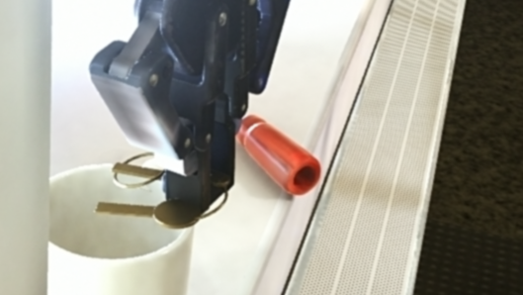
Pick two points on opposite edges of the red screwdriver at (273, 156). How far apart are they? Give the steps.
True span: about 3.1 cm
Edges: (262, 168), (291, 139)
Apparent span = sqrt((291 - 262)^2 + (168 - 139)^2) = 41 px
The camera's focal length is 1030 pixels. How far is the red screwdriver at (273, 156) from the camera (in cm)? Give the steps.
Depth = focal length * true span / apparent span = 1030 * 3.1 / 41 = 77.9 cm
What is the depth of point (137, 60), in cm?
40.1
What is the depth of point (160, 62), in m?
0.400
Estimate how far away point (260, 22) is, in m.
0.489
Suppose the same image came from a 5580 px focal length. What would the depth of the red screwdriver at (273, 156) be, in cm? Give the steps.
Depth = focal length * true span / apparent span = 5580 * 3.1 / 41 = 421.9 cm
